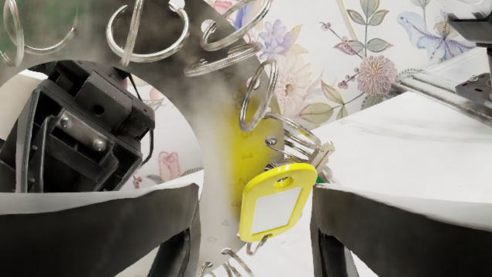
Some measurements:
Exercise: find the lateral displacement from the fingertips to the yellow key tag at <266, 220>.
Right 0.3 centimetres.

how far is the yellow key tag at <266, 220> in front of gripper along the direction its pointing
About 2.0 centimetres.

